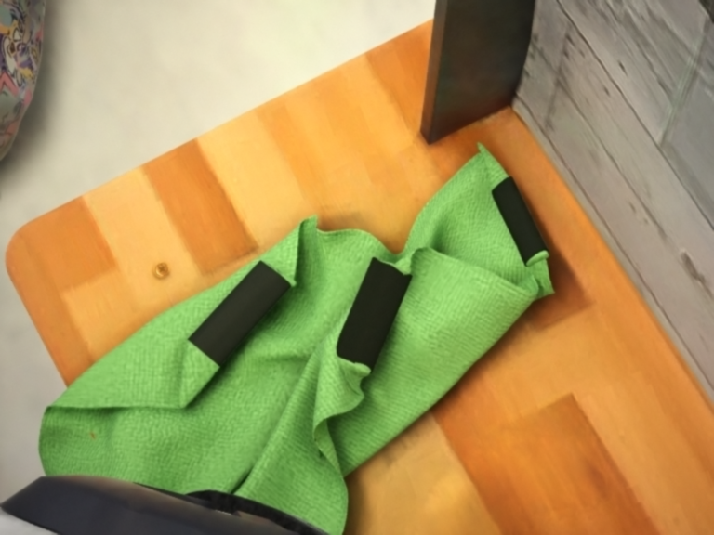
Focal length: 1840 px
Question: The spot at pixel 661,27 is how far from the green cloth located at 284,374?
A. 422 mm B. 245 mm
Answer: B. 245 mm

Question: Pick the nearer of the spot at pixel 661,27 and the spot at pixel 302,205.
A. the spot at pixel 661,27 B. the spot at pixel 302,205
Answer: A. the spot at pixel 661,27

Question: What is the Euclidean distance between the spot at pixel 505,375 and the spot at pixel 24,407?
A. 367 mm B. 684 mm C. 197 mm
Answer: B. 684 mm

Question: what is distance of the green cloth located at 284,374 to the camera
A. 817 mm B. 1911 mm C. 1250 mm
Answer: A. 817 mm

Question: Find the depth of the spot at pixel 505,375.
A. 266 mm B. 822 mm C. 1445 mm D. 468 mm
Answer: B. 822 mm

